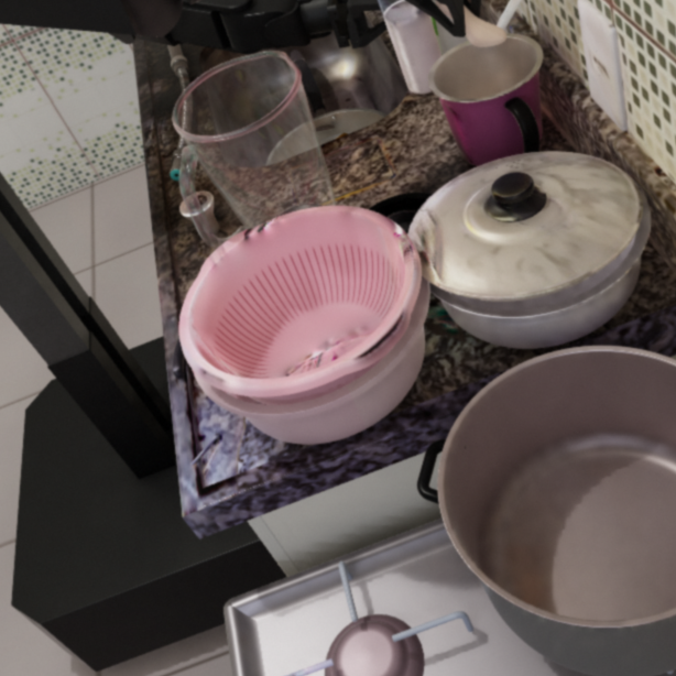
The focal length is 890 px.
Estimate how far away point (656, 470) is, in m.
0.792
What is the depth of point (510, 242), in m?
0.781
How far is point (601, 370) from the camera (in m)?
0.767
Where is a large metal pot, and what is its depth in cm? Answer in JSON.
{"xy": [606, 558], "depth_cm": 75.0}
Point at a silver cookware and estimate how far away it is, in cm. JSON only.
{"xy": [524, 221], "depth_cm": 79.0}
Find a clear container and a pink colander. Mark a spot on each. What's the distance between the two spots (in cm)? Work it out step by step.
Clear container: at (258, 160), depth ≈ 84.9 cm
Pink colander: at (263, 293), depth ≈ 90.9 cm
Offset in the image plane ≈ 12.9 cm
Depth offset = 90.9 - 84.9 = 6.0 cm
Total distance = √(offset in the image plane² + depth offset²) = √(12.9² + 6.0²) = 14.2 cm
